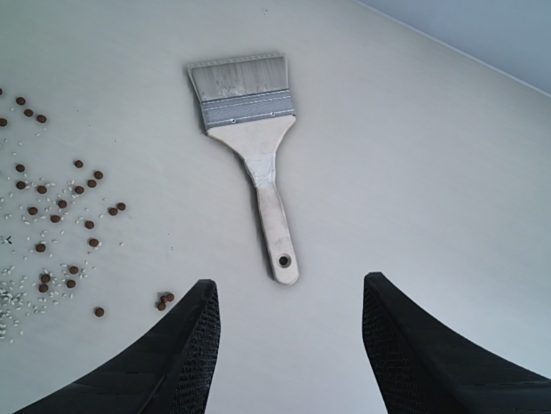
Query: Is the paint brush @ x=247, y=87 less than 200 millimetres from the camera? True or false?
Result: false
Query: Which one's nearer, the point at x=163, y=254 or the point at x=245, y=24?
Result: the point at x=163, y=254
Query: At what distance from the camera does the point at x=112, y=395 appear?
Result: 63 millimetres
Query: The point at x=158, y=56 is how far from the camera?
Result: 372 millimetres
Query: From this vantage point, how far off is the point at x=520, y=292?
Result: 386 millimetres
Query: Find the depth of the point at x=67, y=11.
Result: 366 millimetres
